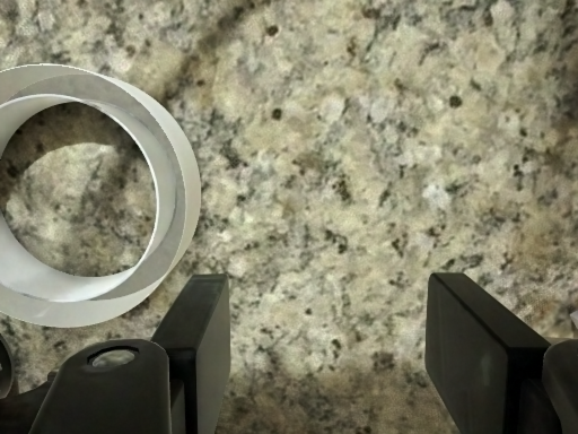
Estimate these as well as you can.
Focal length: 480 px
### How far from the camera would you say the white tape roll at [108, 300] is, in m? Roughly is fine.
Somewhere near 0.19 metres.

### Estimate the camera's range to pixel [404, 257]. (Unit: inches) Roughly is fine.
It's roughly 8 inches from the lens.

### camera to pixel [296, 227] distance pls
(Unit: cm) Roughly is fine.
The camera is 21 centimetres from pixel [296, 227].

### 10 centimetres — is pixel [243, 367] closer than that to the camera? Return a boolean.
False

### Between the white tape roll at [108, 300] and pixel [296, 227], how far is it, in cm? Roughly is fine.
~8 centimetres

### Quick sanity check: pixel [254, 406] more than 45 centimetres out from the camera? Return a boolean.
False

